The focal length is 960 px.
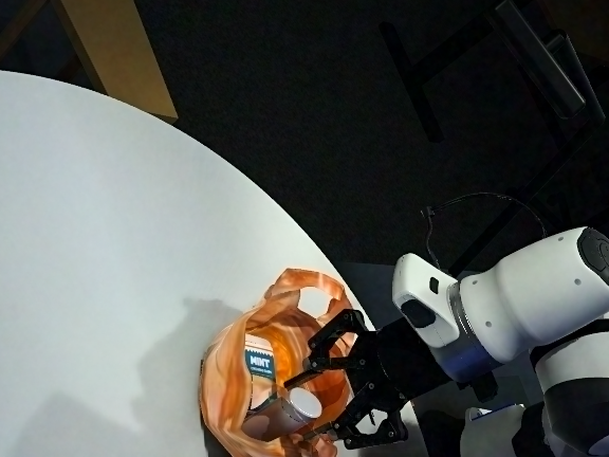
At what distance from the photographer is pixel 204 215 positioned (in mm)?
1199

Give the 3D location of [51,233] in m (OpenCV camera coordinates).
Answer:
(-0.267, 0.005, 1.023)

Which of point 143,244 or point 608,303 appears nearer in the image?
point 608,303

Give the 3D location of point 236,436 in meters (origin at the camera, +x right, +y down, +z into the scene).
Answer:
(-0.069, 0.209, 0.970)

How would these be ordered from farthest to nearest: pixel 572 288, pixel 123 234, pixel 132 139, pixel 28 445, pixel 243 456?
pixel 132 139
pixel 123 234
pixel 243 456
pixel 28 445
pixel 572 288

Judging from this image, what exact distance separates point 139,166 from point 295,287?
245mm

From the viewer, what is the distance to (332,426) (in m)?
0.952

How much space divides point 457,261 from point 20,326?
980mm

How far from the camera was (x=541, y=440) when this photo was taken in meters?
1.351

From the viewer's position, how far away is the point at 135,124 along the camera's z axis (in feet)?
3.922

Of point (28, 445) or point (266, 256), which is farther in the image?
point (266, 256)

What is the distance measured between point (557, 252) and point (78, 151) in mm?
564

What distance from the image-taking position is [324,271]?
130.7 cm

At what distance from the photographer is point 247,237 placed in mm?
1234

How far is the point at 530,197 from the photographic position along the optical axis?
5.317 ft

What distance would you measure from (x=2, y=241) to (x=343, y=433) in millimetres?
391

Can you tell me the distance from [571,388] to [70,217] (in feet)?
1.813

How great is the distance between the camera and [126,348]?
3.330ft

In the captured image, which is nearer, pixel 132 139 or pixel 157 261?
pixel 157 261

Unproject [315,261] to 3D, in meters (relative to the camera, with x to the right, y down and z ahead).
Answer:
(0.015, 0.045, 1.305)

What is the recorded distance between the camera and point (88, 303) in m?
1.010

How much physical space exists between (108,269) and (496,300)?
43.4cm

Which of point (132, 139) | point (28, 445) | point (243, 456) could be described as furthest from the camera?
point (132, 139)
